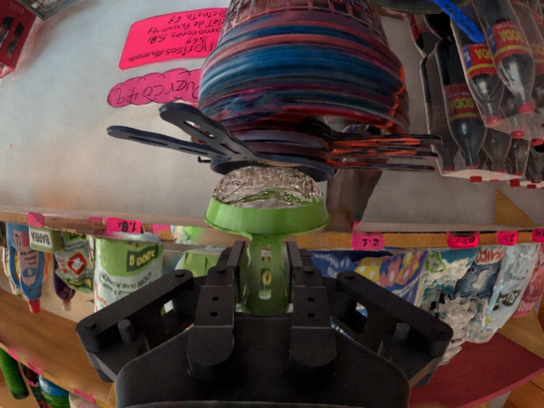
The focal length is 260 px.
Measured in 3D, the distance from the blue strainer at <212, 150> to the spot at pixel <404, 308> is 20 cm.
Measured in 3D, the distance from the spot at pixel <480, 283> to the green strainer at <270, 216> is 43 cm.
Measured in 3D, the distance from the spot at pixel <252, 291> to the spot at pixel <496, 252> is 47 cm.
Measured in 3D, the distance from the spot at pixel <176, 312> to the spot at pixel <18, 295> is 96 cm.
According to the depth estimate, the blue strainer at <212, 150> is 23 cm from the camera.
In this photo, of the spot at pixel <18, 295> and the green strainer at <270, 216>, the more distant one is the spot at pixel <18, 295>.
